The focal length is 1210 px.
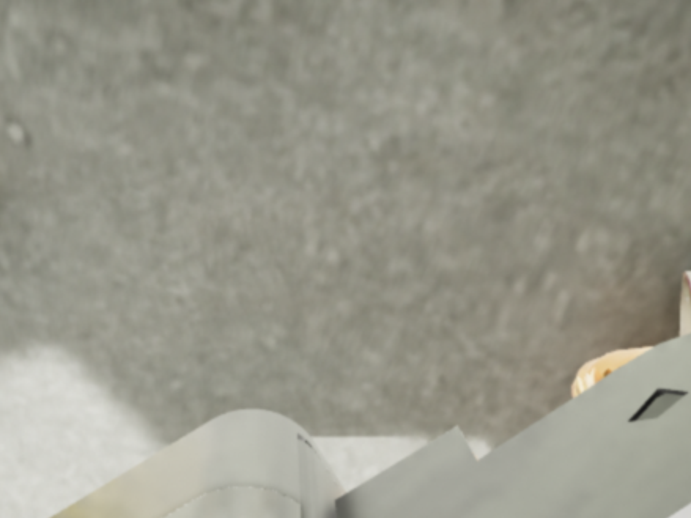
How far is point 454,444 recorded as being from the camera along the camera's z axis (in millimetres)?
67

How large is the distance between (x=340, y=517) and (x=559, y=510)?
0.059 ft

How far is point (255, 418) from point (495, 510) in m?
0.022

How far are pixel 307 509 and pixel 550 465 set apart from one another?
13mm

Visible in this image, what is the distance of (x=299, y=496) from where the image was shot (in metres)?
0.061

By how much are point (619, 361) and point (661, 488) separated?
0.134 m

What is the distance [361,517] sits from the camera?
6.5 cm

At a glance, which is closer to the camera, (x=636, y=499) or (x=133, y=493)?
(x=636, y=499)

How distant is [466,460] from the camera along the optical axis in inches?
2.50

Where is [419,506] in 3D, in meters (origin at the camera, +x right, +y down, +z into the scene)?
(0.004, 0.012, 0.061)

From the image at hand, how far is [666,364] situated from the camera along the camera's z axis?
5.9 centimetres

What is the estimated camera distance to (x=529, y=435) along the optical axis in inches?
2.42

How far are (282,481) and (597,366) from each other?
125 millimetres

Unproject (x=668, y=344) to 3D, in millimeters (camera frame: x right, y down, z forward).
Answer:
(16, 4, 61)

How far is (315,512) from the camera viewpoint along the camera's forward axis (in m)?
0.062

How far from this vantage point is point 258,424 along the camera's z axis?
0.237 feet

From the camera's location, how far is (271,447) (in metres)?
0.068

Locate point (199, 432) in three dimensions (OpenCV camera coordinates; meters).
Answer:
(-0.009, 0.011, 0.074)
